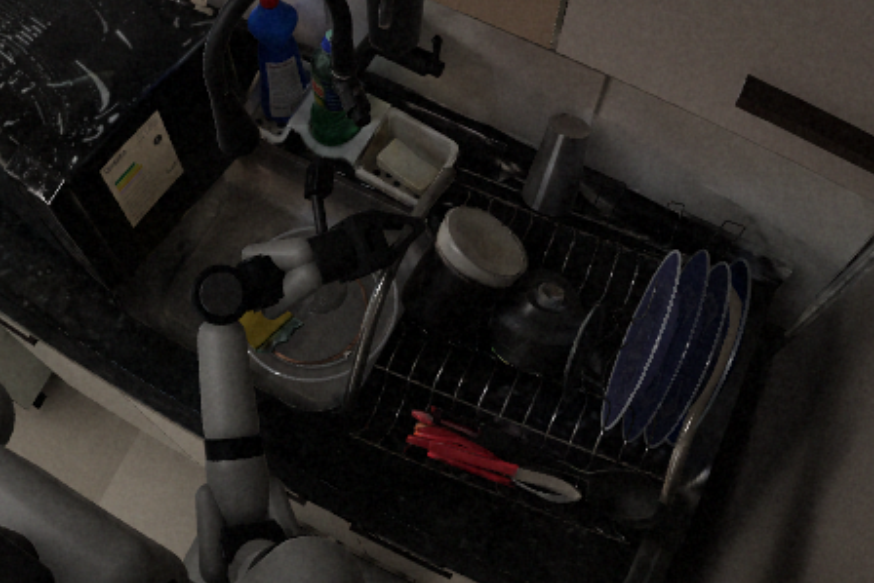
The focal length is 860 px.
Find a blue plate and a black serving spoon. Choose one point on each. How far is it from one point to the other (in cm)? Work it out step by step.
Blue plate: at (629, 387), depth ≈ 105.3 cm
Black serving spoon: at (625, 486), depth ≈ 101.8 cm
Difference in the image plane ≈ 11.9 cm
Depth difference = 105.3 − 101.8 = 3.5 cm
Total distance = √(difference in the image plane² + depth difference²) = √(11.9² + 3.5²) = 12.4 cm
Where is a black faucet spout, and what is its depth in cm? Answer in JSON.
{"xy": [240, 131], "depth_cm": 84.6}
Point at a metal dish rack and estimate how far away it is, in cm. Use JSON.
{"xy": [424, 207], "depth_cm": 100.5}
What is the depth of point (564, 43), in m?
0.541
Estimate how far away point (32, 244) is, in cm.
107.4
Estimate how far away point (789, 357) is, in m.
1.111
